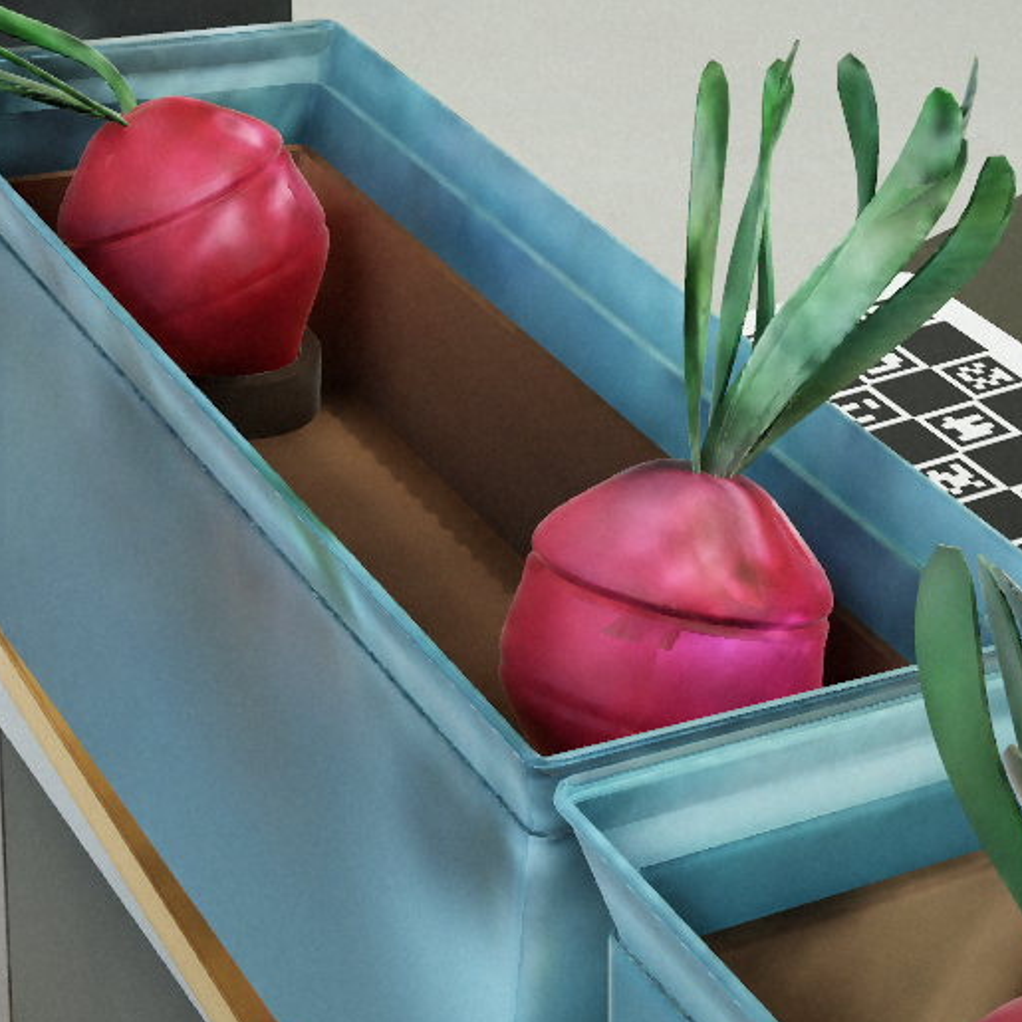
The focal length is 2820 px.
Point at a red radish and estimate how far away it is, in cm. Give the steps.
Position in the image: (195, 237)
Edge pixels: (4, 8), (303, 331)
Apparent size = √((303 - 4)² + (331 - 8)²) = 440 px
Actual size ≈ 8.6 cm
Distance from the camera = focal length · actual size / apparent size = 2820 · 8.6 / 440 = 55.1 cm
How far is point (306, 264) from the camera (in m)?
0.553
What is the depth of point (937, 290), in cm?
43.2
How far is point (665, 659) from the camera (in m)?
0.417
